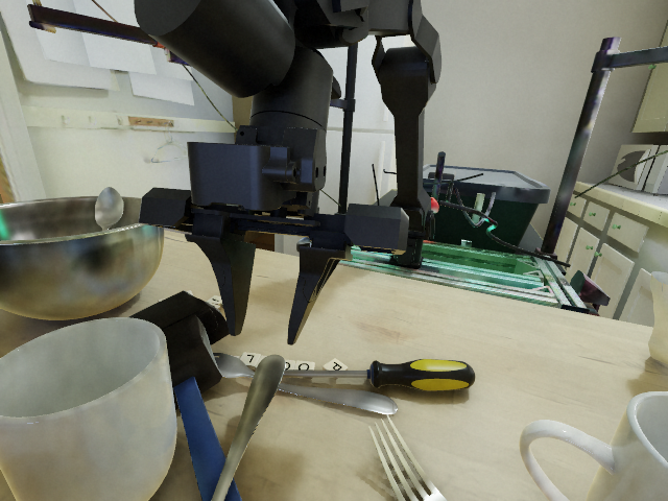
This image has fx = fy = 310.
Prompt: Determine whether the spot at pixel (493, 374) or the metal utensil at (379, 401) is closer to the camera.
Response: The metal utensil at (379, 401)

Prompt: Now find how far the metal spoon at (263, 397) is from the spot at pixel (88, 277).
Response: Approximately 9.4 in

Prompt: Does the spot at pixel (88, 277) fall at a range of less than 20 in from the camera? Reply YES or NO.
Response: YES

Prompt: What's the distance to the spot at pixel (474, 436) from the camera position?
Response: Approximately 9.9 in

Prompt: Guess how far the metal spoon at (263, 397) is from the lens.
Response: Approximately 9.1 in

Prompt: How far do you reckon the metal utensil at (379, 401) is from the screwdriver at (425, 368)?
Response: Approximately 2.0 in

